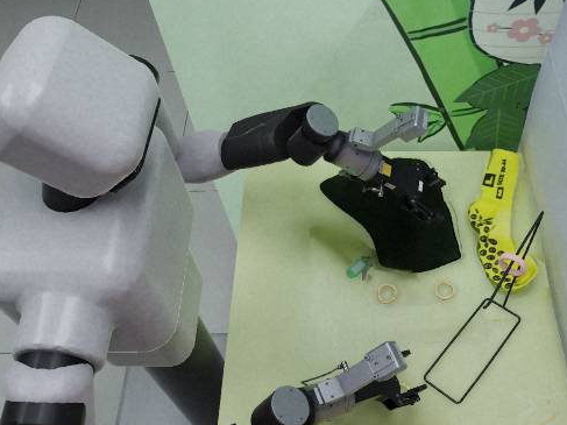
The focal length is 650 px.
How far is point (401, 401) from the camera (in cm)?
101.7
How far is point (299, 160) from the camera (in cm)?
107.7
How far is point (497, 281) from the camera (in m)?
1.22
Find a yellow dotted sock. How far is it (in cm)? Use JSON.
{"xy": [482, 212], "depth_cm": 131.3}
